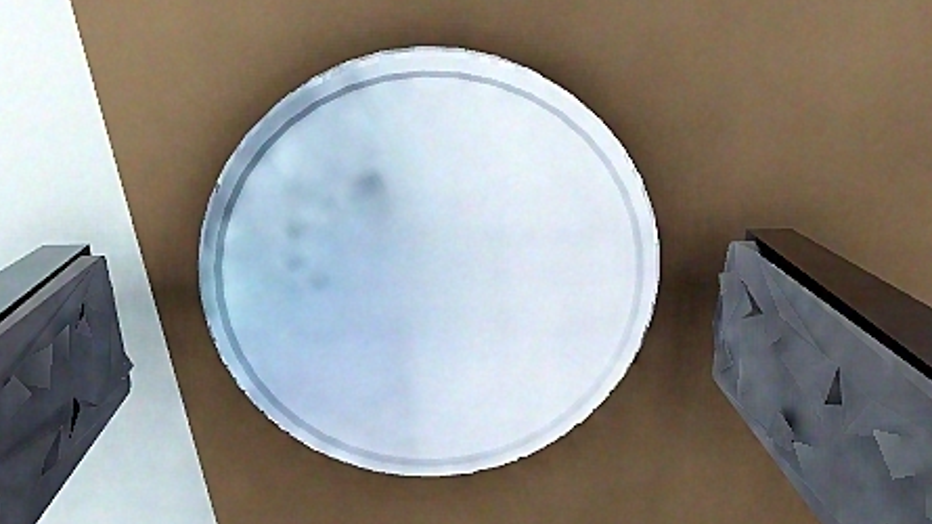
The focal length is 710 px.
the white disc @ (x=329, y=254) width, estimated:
49 mm
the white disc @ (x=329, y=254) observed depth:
75 mm
